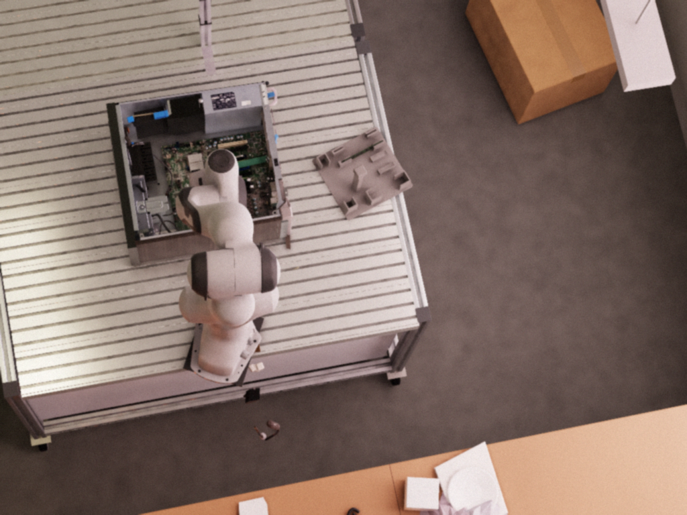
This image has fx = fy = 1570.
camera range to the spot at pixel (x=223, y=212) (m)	3.76
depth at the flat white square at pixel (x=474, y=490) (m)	4.37
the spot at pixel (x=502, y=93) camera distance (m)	5.53
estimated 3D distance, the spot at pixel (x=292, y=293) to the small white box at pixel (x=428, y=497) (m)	0.68
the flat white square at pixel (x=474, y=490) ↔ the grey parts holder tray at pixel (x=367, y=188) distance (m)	0.91
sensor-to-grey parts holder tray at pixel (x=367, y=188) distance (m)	4.52
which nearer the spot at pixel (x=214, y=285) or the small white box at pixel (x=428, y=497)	spot at pixel (x=214, y=285)
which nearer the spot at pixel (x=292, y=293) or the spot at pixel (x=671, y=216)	spot at pixel (x=292, y=293)
